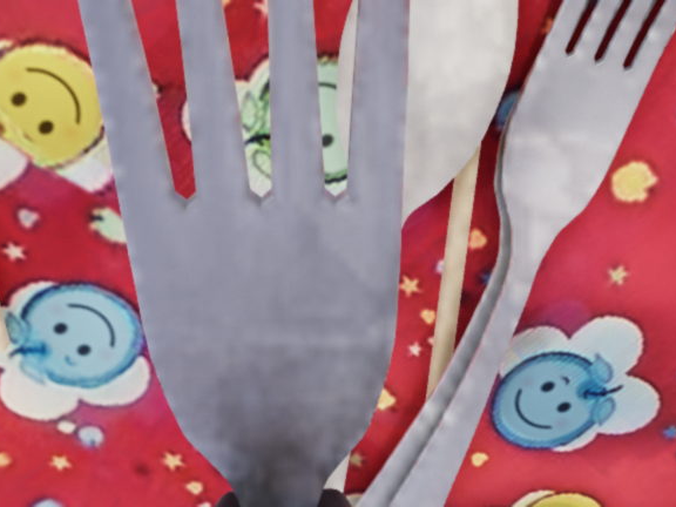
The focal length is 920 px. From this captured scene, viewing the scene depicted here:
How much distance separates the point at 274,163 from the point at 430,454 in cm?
15.3

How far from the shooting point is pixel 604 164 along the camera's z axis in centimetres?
18.6

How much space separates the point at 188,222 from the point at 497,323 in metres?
0.13

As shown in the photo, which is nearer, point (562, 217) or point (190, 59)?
point (190, 59)

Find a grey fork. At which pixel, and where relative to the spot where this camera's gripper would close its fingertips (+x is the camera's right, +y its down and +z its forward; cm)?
(555, 187), offset (5.0, -4.6, 7.9)

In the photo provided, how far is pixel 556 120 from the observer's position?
18.1 cm

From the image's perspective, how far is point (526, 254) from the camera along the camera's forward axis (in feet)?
0.62

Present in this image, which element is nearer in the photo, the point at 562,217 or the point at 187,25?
the point at 187,25

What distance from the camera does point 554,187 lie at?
18.6cm

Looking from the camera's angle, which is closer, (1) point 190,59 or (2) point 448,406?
(1) point 190,59

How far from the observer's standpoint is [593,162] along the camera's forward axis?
18.6cm

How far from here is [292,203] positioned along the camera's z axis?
0.07 meters

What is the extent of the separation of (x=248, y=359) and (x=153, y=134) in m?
0.03

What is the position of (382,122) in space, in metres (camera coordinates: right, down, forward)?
(0.003, -0.010, 0.067)

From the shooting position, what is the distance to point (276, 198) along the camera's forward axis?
0.07 meters

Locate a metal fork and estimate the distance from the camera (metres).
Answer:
[249, 322], 0.084 metres

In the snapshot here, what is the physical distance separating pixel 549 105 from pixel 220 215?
0.12 metres

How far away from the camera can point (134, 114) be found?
0.07 meters

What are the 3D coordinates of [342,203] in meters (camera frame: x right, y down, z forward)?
(0.000, -0.004, 0.074)
